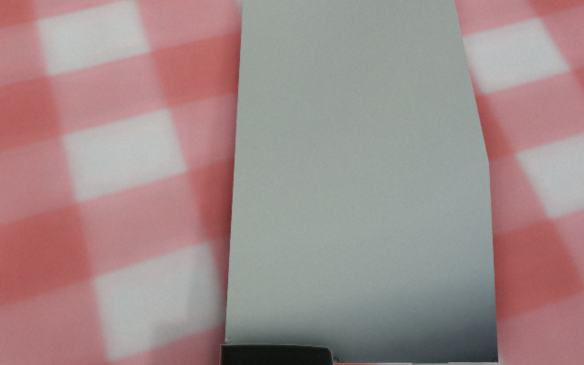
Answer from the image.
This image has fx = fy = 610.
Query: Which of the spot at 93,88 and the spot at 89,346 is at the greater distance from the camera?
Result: spot at 93,88
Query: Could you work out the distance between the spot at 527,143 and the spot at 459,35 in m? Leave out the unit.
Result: 0.048
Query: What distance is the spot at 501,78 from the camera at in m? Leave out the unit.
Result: 0.225
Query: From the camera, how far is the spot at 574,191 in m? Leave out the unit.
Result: 0.207
